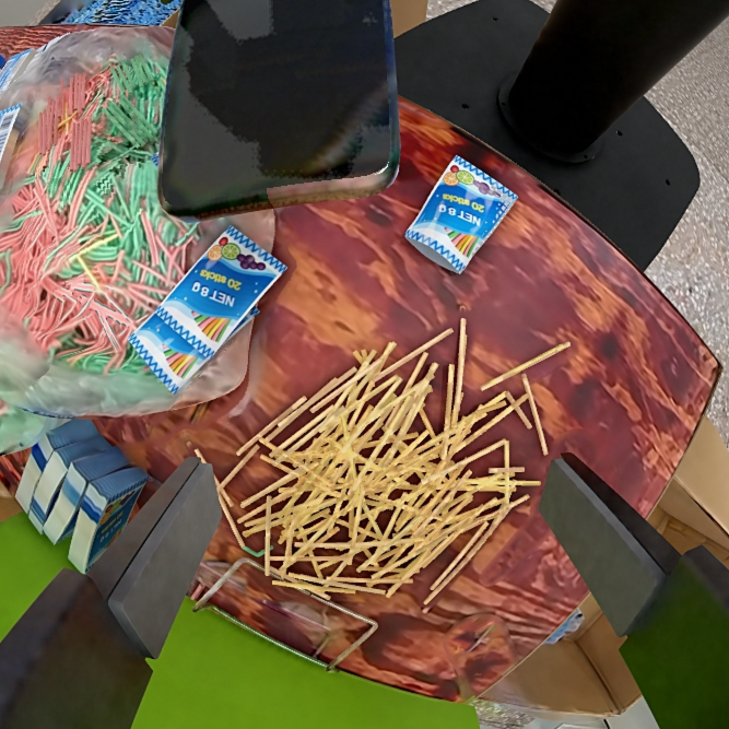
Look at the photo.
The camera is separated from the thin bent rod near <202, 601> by 23.5 centimeters.
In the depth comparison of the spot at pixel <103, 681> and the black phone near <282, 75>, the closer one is the spot at pixel <103, 681>.
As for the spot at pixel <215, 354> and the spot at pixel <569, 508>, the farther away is the spot at pixel <215, 354>.
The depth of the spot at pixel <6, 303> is 20.0 centimeters.
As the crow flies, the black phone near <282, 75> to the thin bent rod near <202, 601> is 33.3 centimeters.
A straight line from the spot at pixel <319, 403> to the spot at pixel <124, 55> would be 44.0 centimeters long.
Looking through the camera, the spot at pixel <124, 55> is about 23.9 centimeters away.
